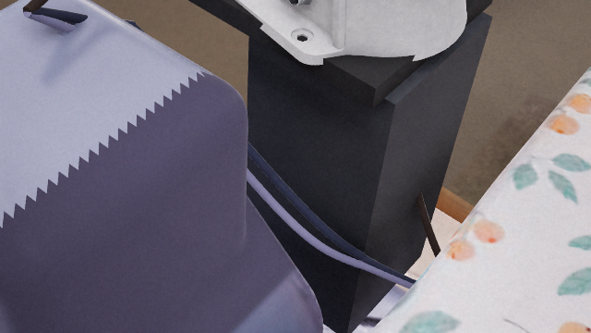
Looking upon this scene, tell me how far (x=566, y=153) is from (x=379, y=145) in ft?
0.45

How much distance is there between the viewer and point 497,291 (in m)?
0.48

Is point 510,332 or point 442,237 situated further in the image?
point 442,237

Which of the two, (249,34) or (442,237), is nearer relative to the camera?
(249,34)

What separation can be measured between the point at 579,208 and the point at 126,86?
12.04 inches

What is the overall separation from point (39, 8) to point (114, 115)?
9.1 centimetres

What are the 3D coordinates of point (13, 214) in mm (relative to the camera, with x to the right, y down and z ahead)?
(-159, 27, 462)

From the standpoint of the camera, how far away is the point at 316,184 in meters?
0.71

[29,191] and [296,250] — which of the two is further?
[296,250]

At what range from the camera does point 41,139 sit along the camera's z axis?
19.76 inches

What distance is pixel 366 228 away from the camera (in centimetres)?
70.0

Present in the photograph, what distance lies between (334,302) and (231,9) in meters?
0.32

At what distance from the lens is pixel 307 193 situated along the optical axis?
2.392ft

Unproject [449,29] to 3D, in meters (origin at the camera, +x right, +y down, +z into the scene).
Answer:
(0.114, -0.101, 0.605)

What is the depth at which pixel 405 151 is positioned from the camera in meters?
0.67

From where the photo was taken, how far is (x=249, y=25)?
62.2cm

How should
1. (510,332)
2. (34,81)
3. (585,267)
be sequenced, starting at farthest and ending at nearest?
(34,81) > (585,267) > (510,332)

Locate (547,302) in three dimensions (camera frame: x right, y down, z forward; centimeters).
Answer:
(14.8, 8.0, 48.1)

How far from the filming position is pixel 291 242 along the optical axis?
0.80 m

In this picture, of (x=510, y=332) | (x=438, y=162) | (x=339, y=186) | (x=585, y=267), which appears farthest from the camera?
(x=438, y=162)

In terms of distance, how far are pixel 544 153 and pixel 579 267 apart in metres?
0.09

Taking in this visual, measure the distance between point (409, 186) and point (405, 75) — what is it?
15.3 cm

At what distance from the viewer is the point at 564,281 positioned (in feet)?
1.62
